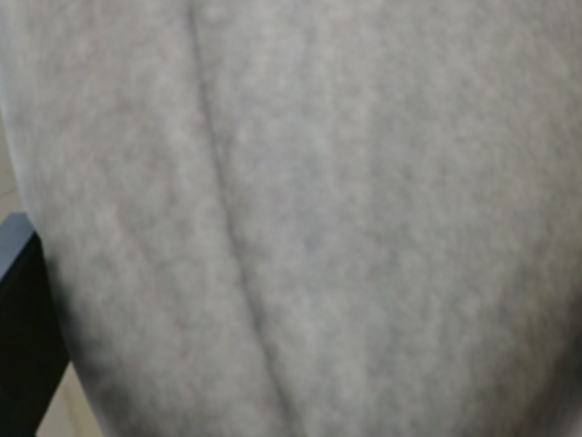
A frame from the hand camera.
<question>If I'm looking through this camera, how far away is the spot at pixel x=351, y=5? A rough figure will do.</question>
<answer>About 4 inches</answer>
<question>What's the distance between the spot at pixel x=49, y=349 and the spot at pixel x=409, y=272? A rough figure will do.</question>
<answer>About 2 inches</answer>
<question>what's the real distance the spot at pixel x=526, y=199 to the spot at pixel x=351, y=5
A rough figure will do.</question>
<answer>About 1 inch</answer>
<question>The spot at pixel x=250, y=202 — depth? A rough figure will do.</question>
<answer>About 4 inches</answer>
